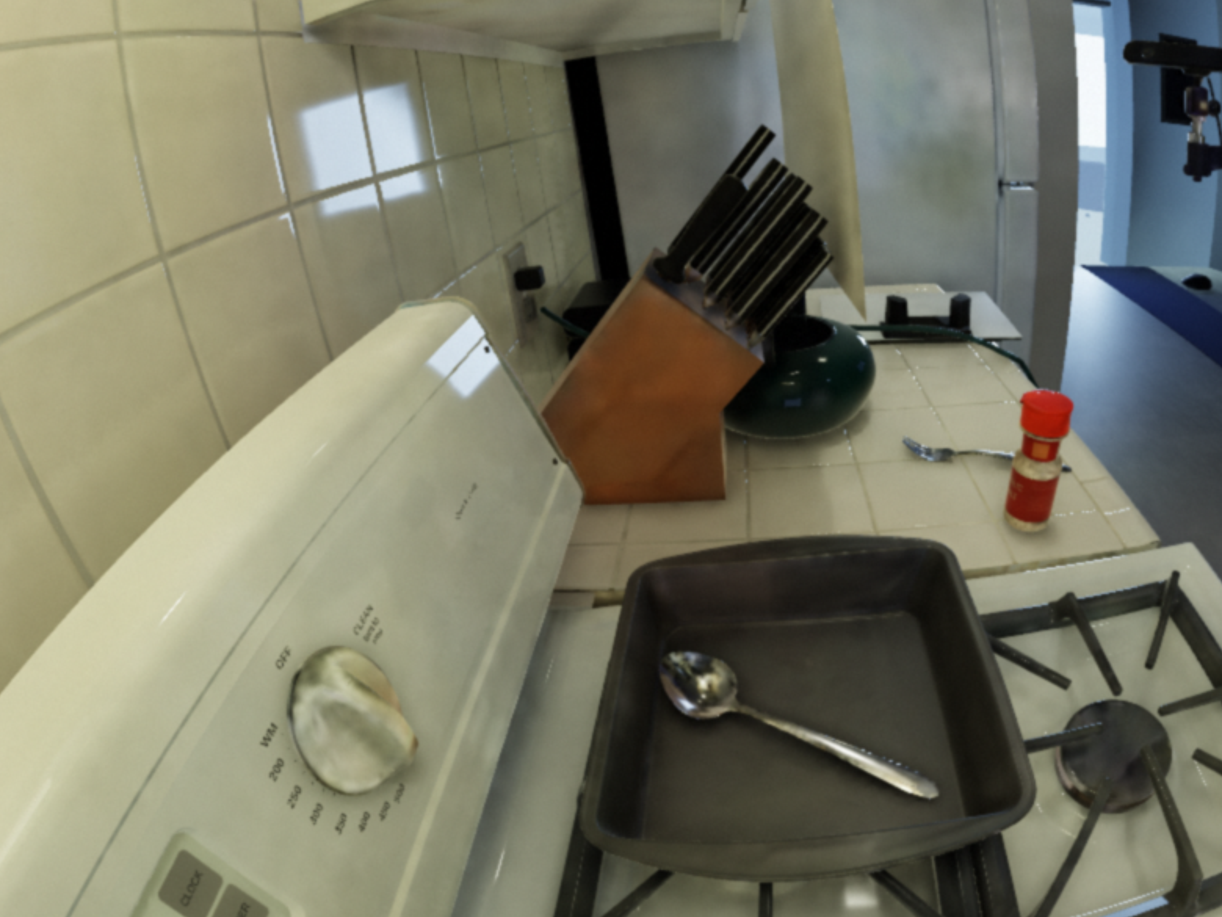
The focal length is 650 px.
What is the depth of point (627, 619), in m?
0.388
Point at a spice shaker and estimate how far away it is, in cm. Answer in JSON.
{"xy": [1030, 486], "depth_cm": 46.9}
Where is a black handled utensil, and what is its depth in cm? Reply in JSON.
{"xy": [729, 185], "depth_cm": 48.7}
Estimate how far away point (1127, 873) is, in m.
0.239
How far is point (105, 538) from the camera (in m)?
0.202
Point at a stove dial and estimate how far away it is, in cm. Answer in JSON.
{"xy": [351, 718], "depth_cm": 18.6}
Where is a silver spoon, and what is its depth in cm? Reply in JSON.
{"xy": [685, 673], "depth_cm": 38.5}
